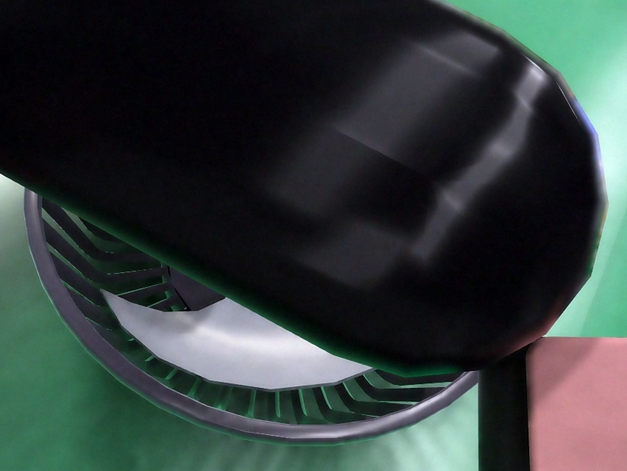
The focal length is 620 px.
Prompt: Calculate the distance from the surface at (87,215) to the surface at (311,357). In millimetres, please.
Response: Approximately 100 millimeters.

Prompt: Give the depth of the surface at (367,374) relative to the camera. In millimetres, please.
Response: Approximately 210 millimeters.

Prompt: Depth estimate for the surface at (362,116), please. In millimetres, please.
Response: Approximately 72 millimeters.

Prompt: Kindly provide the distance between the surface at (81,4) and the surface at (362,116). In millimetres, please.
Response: Approximately 36 millimeters.

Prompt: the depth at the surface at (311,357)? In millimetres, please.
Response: Approximately 166 millimeters.

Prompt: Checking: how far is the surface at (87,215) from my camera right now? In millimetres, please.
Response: Approximately 76 millimeters.

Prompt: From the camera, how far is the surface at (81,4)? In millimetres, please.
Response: Approximately 74 millimeters.

